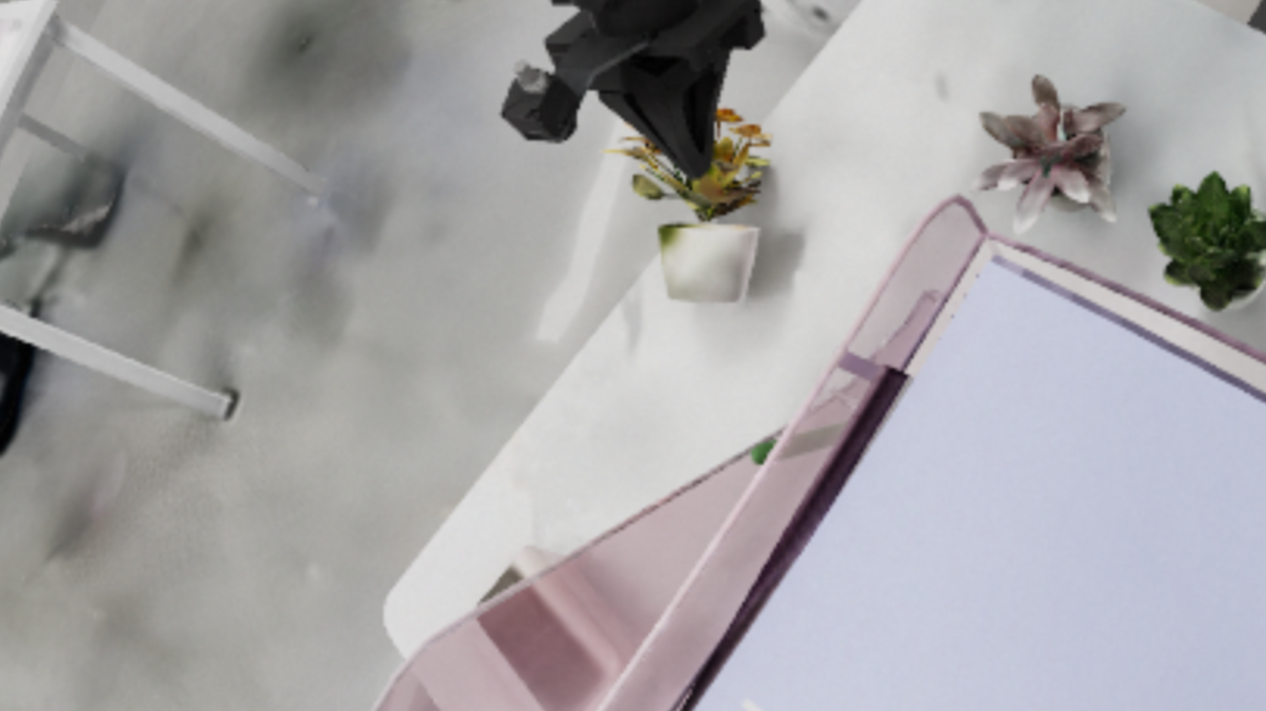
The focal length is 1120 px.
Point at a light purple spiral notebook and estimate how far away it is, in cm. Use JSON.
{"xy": [1064, 550], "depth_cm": 34.8}
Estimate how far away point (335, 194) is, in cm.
226.0
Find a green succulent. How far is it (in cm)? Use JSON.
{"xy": [1230, 269], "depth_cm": 53.9}
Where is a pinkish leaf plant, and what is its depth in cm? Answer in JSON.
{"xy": [1077, 151], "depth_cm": 59.7}
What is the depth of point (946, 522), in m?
0.372
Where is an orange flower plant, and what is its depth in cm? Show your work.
Location: (718, 254)
Edge pixels: (661, 261), (751, 266)
Size in pixels = sqrt((751 - 661)**2 + (266 - 261)**2) = 90 px
Actual size ~ 5.7 cm
Depth = focal length * actual size / size in pixels = 1120 * 5.7 / 90 = 70.9 cm
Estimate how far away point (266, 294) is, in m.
2.273
